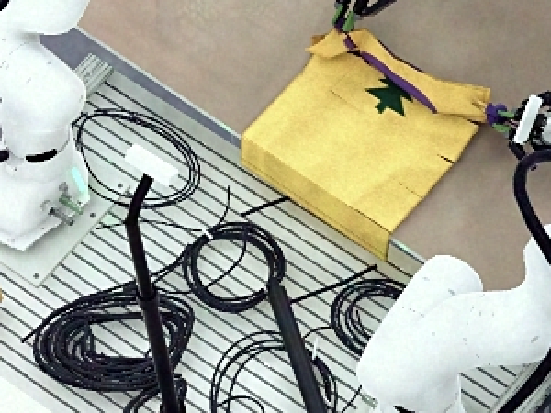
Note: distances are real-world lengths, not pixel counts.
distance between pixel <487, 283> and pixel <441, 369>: 0.4 m
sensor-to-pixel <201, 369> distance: 4.4 m
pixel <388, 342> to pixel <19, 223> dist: 0.8 m
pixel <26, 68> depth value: 4.3 m
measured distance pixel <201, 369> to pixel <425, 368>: 0.6 m
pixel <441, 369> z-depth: 3.9 m
